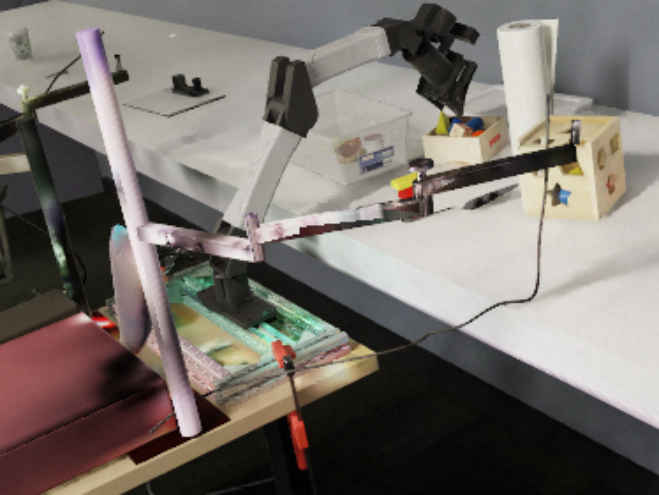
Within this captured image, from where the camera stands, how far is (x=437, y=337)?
3425 mm

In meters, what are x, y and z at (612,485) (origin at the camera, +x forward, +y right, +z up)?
(2.882, 0.742, -0.621)

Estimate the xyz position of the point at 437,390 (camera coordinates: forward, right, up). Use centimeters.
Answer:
(347.5, 34.4, -44.9)

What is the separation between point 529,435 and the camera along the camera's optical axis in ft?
10.298

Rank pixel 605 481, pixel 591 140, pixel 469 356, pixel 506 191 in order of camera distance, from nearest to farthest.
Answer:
pixel 591 140 < pixel 506 191 < pixel 605 481 < pixel 469 356

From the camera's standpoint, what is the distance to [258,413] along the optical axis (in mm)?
1741

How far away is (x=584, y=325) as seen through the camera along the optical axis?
1546mm

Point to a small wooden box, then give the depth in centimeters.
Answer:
(459,155), 221.9 centimeters

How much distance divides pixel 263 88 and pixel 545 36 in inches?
46.64

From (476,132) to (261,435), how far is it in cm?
153.5

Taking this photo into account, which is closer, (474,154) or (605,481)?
(474,154)

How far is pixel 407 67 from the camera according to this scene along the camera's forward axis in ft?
9.885

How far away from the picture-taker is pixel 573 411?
2944mm

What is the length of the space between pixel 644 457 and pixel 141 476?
1546 millimetres

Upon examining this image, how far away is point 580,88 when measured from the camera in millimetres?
2448

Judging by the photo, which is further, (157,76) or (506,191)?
(157,76)

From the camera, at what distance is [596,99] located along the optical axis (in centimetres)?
241.7

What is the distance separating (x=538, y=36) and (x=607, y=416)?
1.195m
